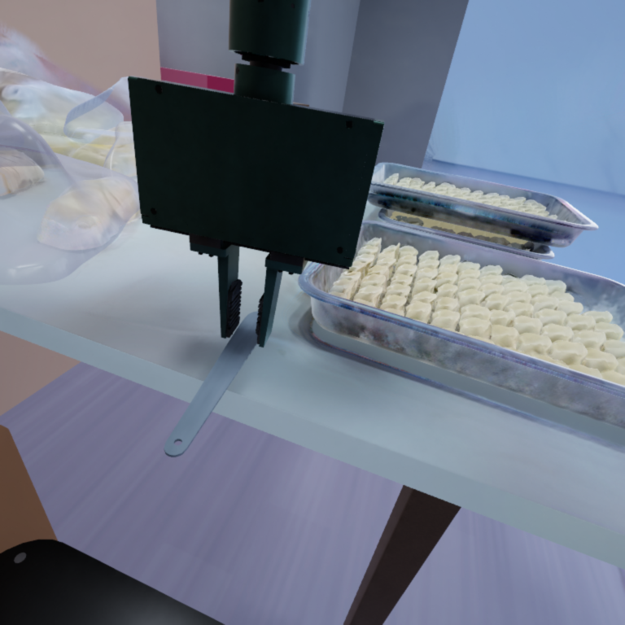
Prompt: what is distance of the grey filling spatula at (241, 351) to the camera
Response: The photo places the grey filling spatula at (241, 351) at a depth of 29.2 cm.

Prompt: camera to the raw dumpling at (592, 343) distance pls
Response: The raw dumpling at (592, 343) lies at roughly 36.7 cm from the camera.

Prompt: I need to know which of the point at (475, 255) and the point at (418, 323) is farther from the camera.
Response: Given the point at (475, 255) and the point at (418, 323), the farther one from the lens is the point at (475, 255).

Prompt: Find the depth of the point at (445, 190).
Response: From the lens, the point at (445, 190) is about 75.7 cm away.

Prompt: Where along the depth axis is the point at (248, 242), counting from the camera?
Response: In camera coordinates, the point at (248, 242) has a depth of 24.3 cm.

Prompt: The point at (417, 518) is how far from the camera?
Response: The camera is separated from the point at (417, 518) by 41.0 cm.

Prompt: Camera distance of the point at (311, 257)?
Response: Measured from the camera, the point at (311, 257) is 24.0 cm away.

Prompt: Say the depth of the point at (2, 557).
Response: The camera is separated from the point at (2, 557) by 45.1 cm.

